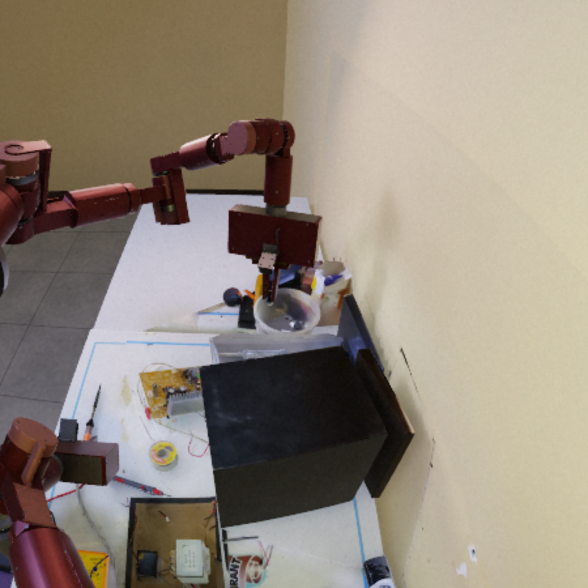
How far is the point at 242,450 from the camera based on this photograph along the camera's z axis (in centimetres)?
51.3

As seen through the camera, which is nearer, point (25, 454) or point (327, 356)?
point (25, 454)

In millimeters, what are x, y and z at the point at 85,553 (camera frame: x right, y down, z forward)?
(-310, 417, 542)

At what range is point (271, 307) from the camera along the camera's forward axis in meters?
1.025

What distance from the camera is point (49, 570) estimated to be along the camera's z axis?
0.748 ft

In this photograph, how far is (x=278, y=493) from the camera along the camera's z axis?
585 millimetres

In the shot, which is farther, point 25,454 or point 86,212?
point 86,212

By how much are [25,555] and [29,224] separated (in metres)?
0.591

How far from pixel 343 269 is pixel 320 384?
0.488m

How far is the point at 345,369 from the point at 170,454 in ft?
1.145

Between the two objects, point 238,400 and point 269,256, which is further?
point 269,256

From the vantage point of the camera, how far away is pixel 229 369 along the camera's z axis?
61.1 centimetres

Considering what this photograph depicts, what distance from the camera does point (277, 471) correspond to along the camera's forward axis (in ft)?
1.741

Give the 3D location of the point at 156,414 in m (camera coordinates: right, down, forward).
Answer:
(-0.252, 0.229, 0.760)

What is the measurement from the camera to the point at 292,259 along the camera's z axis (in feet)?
2.504

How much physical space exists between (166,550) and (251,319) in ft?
1.916

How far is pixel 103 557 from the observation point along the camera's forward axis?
545 millimetres
